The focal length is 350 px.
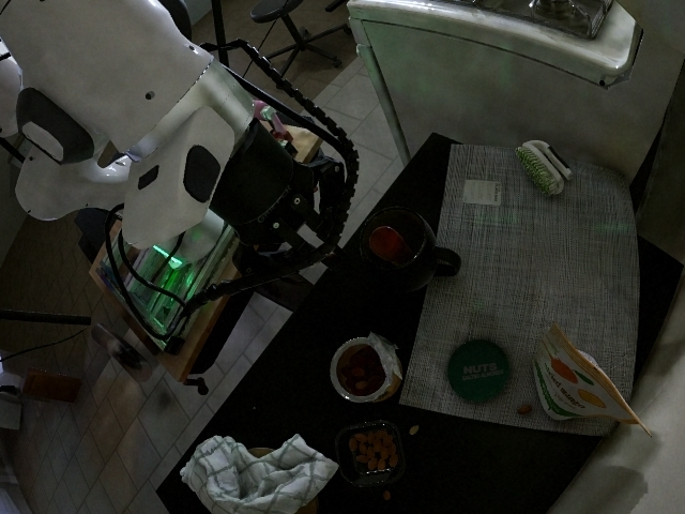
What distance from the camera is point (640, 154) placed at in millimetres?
410

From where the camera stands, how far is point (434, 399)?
0.45 metres

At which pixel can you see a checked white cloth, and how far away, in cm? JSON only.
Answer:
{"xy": [215, 475], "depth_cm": 42.6}

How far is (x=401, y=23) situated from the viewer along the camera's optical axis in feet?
1.86

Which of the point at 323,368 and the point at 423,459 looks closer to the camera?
the point at 423,459

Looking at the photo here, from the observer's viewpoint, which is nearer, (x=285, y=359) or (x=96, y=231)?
(x=285, y=359)

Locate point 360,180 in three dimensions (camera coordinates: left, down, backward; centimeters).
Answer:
(-8.0, -34.7, -157.2)

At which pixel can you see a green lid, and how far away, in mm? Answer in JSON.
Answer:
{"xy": [470, 368], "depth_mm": 439}

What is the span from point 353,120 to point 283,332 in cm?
144.4

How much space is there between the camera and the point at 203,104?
0.18 meters

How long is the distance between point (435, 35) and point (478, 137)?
0.27m

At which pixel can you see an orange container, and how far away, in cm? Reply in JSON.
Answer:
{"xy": [390, 382], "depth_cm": 41.9}

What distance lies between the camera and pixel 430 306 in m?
0.50

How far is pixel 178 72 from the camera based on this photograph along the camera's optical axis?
16.4 centimetres

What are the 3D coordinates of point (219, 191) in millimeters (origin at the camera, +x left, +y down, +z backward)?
(82, -44, -223)

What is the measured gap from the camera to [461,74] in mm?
589

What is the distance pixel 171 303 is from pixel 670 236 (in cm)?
109.5

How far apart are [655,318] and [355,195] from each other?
1.30 metres

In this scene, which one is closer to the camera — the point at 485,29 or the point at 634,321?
the point at 634,321

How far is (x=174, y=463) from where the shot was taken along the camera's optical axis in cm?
134.9
